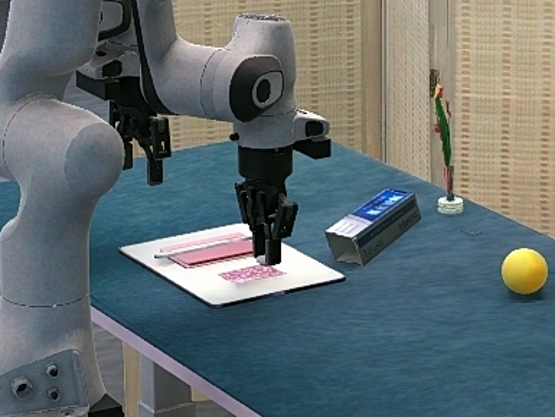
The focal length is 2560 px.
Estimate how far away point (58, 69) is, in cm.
307.7
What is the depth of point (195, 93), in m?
3.377
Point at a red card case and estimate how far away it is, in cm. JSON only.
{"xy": [247, 248], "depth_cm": 371.8}
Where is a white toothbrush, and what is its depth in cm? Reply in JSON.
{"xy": [185, 250], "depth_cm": 370.3}
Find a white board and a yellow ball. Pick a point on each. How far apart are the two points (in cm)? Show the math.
White board: pixel (294, 263), depth ≈ 367.4 cm
Yellow ball: pixel (532, 271), depth ≈ 350.1 cm
Offset across the image ≈ 31.2 cm
Depth offset = 367.4 - 350.1 = 17.3 cm
Distance = √(offset across the image² + depth offset²) = √(31.2² + 17.3²) = 35.7 cm
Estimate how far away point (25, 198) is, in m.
3.072
